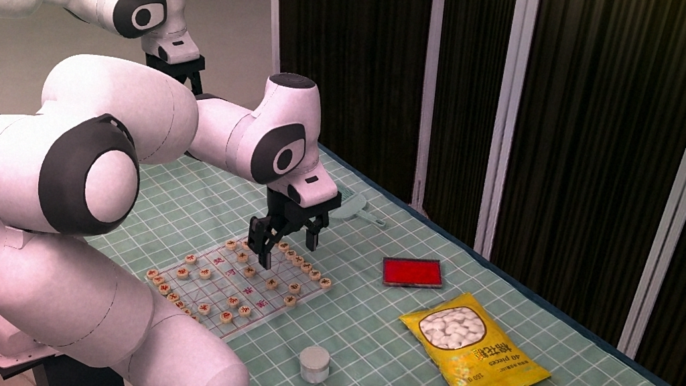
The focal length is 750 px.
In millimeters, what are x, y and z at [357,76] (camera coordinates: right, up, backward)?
(44, 361, -2313)

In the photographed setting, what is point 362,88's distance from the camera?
7.692ft

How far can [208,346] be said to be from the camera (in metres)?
0.90

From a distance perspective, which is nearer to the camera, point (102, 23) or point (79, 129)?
point (79, 129)

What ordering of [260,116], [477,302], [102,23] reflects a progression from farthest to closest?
1. [477,302]
2. [102,23]
3. [260,116]

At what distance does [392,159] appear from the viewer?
8.360 feet

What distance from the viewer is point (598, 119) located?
1674 millimetres

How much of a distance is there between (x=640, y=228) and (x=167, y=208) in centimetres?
108.1

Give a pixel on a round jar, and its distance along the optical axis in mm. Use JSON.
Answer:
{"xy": [319, 379], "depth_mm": 1350}

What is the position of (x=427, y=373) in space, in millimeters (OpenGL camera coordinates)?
(157, -334, -1386)

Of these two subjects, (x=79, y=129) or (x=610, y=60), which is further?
(x=610, y=60)

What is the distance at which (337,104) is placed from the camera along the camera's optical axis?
2.35 metres

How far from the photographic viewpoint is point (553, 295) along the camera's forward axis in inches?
77.43

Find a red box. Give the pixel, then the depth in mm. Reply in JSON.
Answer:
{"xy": [420, 279], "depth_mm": 1588}

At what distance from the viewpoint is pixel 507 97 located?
6.177 feet

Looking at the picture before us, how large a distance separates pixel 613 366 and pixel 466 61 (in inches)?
40.19

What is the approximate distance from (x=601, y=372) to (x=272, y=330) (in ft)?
2.06

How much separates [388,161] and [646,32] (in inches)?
45.53

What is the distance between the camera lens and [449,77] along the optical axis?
228.0 centimetres
